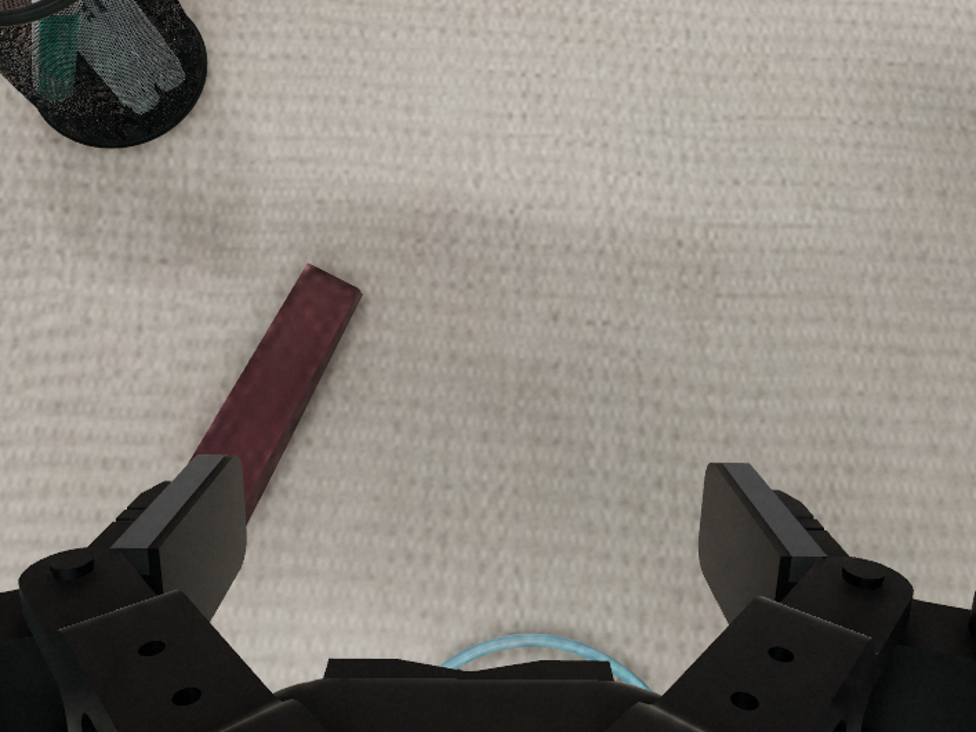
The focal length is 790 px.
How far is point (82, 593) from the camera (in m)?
0.10
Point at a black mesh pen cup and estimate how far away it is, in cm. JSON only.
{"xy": [113, 129], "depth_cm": 37.5}
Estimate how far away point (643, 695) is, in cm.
8.1
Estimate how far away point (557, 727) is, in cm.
7.6
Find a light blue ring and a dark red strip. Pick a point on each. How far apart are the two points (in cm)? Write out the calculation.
Light blue ring: pixel (504, 644), depth ≈ 32.6 cm
Dark red strip: pixel (268, 387), depth ≈ 34.2 cm
Difference across the image ≈ 14.7 cm
Depth difference = 34.2 - 32.6 = 1.6 cm
Total distance = sqrt(difference across the image^2 + depth difference^2) = sqrt(14.7^2 + 1.6^2) = 14.8 cm
